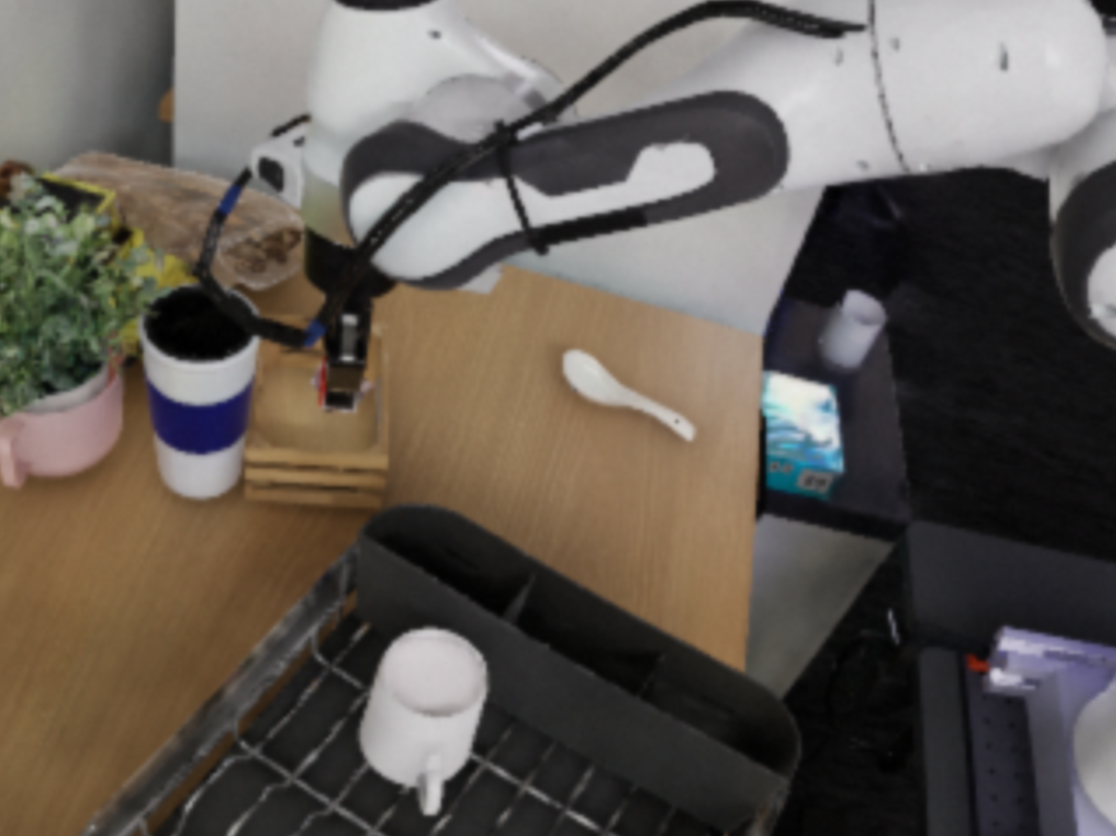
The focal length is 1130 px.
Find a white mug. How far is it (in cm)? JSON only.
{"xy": [404, 732], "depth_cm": 62.3}
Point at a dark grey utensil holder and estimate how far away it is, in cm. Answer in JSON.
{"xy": [547, 683], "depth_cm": 66.0}
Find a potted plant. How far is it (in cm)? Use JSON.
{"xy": [22, 400], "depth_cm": 78.1}
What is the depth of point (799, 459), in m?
1.20
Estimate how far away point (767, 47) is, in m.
0.54
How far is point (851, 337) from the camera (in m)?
1.38
